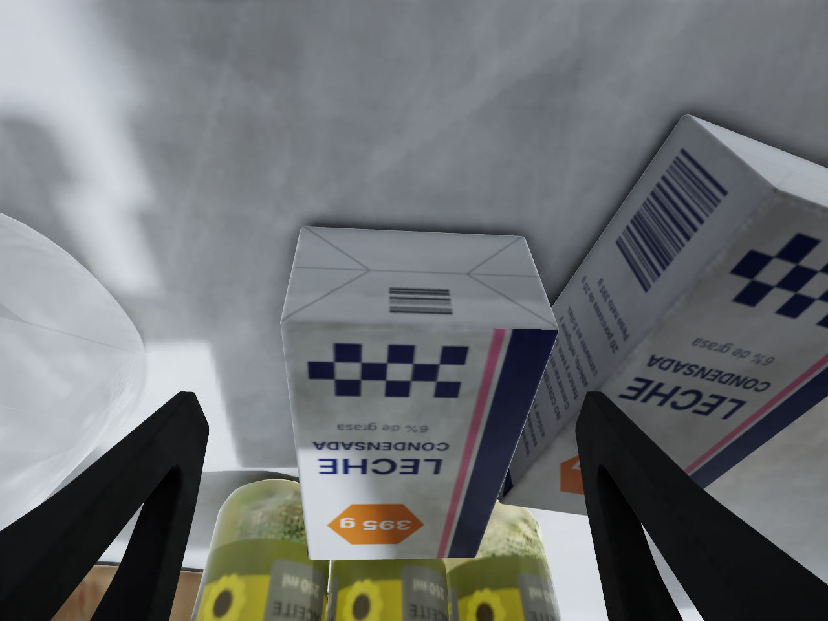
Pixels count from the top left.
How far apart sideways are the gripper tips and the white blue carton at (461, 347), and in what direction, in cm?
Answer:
Right by 1.6 cm
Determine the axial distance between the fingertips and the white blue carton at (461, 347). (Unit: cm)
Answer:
0.9 cm
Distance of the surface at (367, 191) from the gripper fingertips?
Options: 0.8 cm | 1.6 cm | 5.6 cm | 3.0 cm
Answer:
5.6 cm
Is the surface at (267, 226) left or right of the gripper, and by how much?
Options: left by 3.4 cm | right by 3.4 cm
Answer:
left by 3.4 cm
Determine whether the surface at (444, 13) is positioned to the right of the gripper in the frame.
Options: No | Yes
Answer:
Yes
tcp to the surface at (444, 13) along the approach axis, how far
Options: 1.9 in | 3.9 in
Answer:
1.9 in
